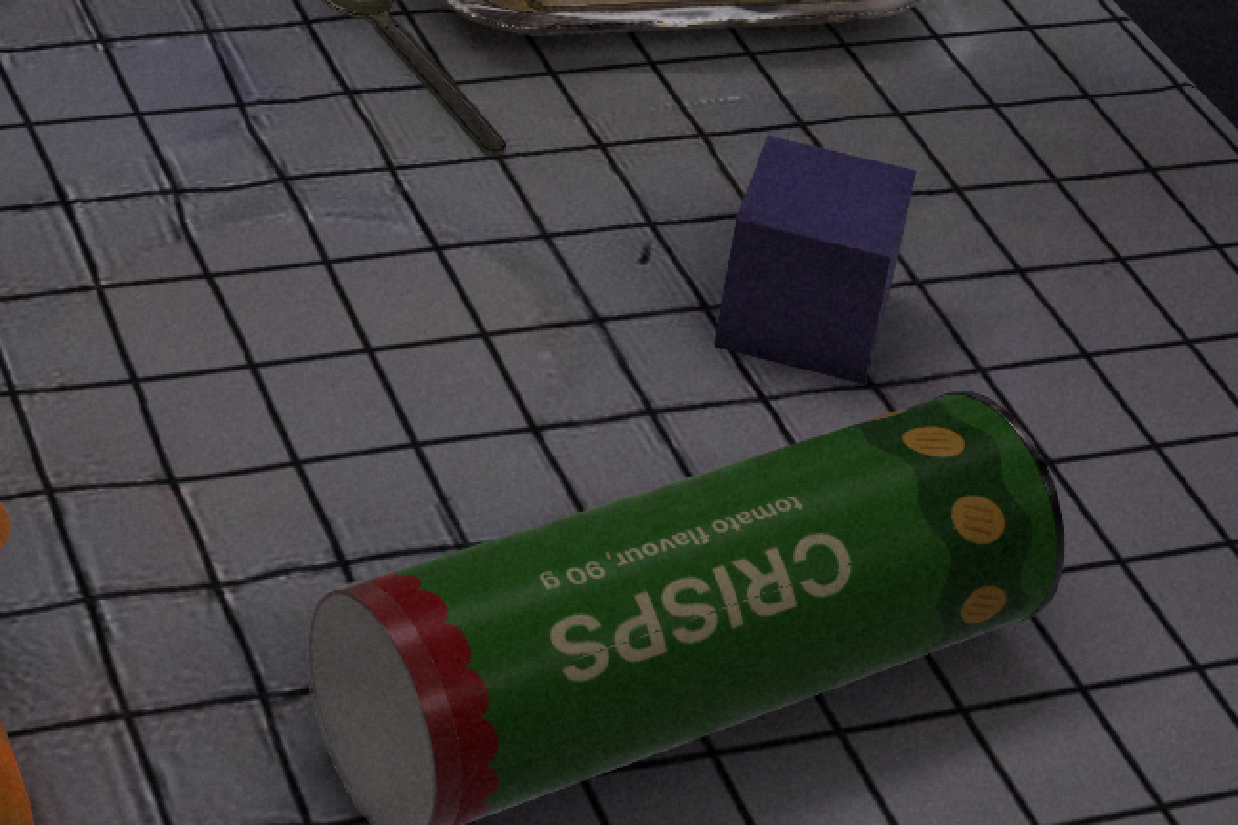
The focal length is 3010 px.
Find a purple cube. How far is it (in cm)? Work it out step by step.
Location: (814, 296)
Opposite edges: (787, 364), (838, 151)
Size in pixels = sqrt((838 - 787)**2 + (364 - 151)**2) = 219 px
Physical size ~ 7.2 cm
Distance = focal length * physical size / size in pixels = 3010 * 7.2 / 219 = 99.0 cm
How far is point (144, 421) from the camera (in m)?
0.922
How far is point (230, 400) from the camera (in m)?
0.934
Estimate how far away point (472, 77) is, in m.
1.091
